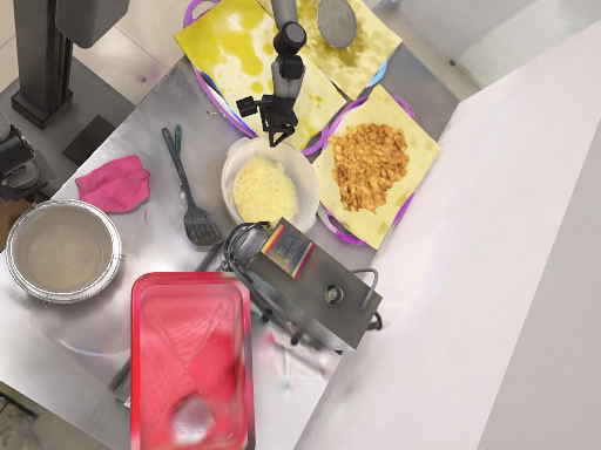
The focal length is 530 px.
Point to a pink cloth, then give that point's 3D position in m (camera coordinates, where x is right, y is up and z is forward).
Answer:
[129,181], at (-0.421, 0.108, 1.309)

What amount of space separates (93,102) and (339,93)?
94.6cm

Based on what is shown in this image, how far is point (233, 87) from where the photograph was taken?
1.497m

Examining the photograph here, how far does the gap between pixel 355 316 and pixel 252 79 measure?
0.781 metres

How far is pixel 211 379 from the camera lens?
1.062 meters

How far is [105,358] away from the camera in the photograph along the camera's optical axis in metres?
1.221

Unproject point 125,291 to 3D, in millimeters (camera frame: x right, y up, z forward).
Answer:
(-420, -159, 1271)

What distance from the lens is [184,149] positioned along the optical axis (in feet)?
4.630

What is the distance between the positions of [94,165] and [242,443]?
744 mm

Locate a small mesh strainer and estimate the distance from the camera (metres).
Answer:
[340, 31], 1.649 metres

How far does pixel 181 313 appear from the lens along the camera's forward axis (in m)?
1.064

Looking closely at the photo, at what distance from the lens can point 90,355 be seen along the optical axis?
1209mm

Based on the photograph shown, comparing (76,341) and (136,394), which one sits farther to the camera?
(76,341)

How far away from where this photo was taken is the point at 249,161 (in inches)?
55.79

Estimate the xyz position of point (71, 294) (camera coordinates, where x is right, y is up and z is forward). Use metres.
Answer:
(-0.467, -0.142, 1.080)

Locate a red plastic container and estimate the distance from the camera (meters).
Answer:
(174, 368), 1.036 meters

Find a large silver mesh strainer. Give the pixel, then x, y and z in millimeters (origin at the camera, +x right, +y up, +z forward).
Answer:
(49,263), at (-538, -82, 1141)

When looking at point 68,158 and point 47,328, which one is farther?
point 68,158

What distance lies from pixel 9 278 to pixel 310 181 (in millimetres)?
755

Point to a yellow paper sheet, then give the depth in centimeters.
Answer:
[377,231], 159.3 centimeters

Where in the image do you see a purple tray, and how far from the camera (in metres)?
(241, 124), 1.472 metres

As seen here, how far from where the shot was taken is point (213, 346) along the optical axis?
42.41 inches

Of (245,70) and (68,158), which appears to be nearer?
(245,70)
